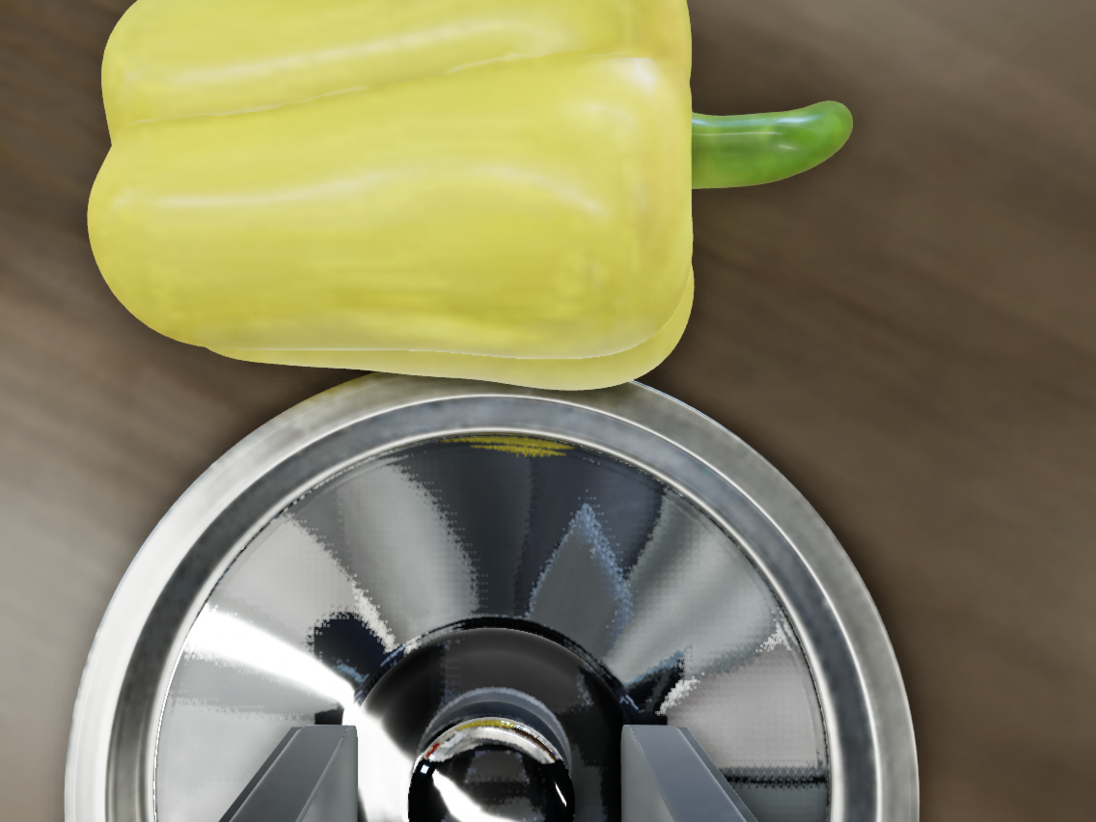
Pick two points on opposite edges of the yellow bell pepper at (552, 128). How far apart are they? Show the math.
Physical span ≈ 6.9 cm
Opposite edges: (102, 87), (833, 154)
Span in the image = √((833 - 102)² + (154 - 87)²) = 734 px
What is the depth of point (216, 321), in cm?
8.2
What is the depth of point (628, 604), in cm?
10.7
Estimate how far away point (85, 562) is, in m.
0.110
